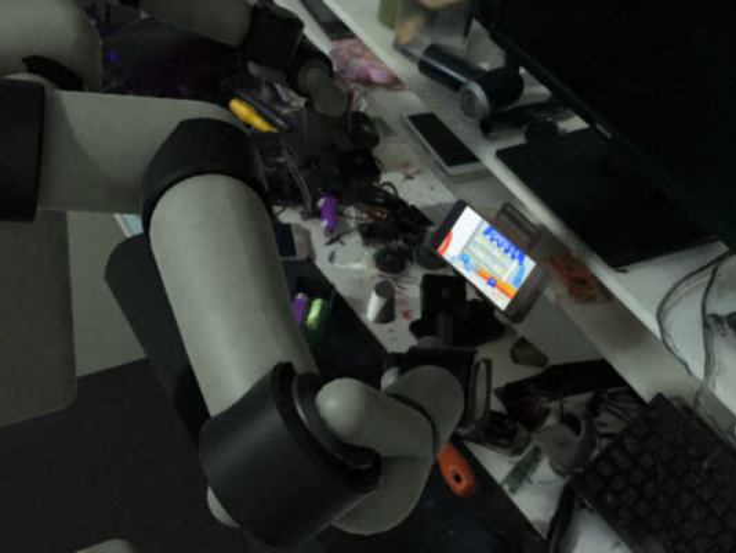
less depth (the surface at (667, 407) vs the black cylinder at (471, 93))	the surface at (667, 407)
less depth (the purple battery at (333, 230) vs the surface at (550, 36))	the surface at (550, 36)
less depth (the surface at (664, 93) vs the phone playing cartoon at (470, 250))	the surface at (664, 93)
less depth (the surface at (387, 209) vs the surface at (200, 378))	the surface at (200, 378)
